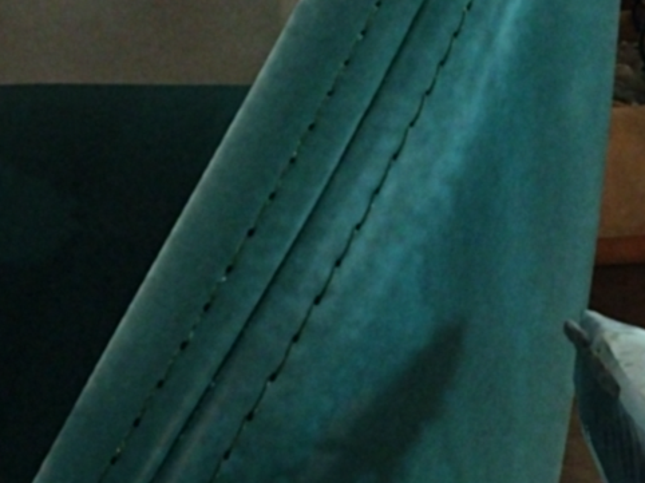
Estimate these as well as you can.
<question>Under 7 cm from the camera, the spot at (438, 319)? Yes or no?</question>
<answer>no</answer>
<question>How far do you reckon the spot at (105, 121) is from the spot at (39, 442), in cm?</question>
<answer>20.1 cm</answer>
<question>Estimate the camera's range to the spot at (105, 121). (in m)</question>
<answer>0.526 m</answer>
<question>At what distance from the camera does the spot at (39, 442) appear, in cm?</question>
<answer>37.3 cm</answer>
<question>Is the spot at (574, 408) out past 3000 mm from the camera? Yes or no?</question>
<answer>no</answer>
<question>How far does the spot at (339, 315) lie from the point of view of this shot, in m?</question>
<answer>0.114 m</answer>
